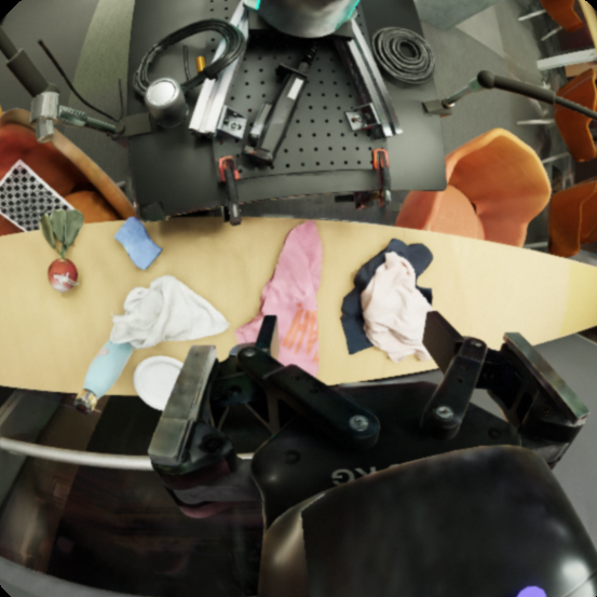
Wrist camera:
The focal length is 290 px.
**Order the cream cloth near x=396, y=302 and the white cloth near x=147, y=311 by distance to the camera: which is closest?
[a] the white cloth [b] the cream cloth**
a

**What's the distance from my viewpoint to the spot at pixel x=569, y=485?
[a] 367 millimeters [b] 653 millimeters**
a

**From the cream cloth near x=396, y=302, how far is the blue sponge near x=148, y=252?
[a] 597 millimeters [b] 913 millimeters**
a

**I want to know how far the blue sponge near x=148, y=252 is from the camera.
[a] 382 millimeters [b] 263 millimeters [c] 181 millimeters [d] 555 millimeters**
d

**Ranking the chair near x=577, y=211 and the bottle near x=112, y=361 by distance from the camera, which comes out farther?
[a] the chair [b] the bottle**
a

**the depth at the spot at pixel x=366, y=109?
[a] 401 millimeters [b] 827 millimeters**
a

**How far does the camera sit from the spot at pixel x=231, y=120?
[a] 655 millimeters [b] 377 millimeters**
b

